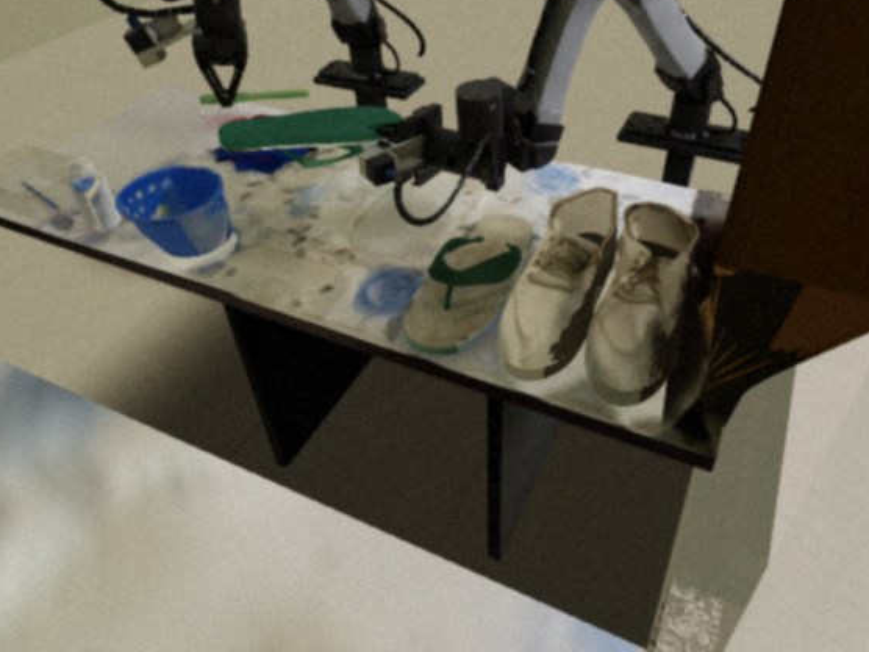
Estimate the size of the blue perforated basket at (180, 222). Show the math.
True span ≈ 12.5 cm
Edges: (131, 220), (227, 204)
Span in pixels = √((227 − 131)² + (220 − 204)²) = 97 px
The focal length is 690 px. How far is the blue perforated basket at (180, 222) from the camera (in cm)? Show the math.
Distance from the camera = focal length × true span ÷ span in pixels = 690 × 12.5 ÷ 97 = 88.9 cm
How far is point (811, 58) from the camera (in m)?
0.42
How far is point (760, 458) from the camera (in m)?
0.81
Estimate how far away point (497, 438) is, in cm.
86.3
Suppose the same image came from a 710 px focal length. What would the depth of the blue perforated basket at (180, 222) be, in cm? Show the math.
Distance from the camera = focal length × true span ÷ span in pixels = 710 × 12.5 ÷ 97 = 91.5 cm
